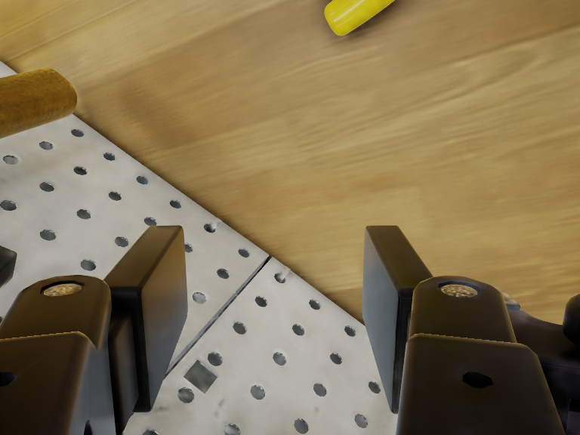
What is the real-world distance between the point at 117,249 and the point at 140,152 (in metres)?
0.084

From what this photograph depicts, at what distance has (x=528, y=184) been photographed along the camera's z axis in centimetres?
26.6

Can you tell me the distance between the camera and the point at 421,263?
9.4 cm

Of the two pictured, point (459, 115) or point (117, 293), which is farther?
point (459, 115)

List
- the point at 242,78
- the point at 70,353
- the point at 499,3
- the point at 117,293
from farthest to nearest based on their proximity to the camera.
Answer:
the point at 242,78
the point at 499,3
the point at 117,293
the point at 70,353

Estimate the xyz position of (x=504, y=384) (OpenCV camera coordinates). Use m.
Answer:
(0.017, 0.013, 0.044)

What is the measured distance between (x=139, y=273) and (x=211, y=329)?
0.189 m

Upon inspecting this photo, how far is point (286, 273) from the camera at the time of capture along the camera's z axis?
32.7cm

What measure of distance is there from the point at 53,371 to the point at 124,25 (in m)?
0.305

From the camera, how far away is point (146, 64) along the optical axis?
0.320m

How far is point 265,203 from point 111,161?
0.097m

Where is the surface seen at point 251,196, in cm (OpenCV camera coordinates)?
(-2.3, -1.2, 32.8)

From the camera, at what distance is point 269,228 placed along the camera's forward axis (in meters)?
0.332

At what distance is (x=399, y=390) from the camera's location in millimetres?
87

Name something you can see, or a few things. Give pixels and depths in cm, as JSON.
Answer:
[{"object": "hammer", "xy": [20, 110], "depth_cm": 26.0}]

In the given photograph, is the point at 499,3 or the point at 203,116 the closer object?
the point at 499,3

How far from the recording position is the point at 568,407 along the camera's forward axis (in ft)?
0.226

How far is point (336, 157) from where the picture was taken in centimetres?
29.8
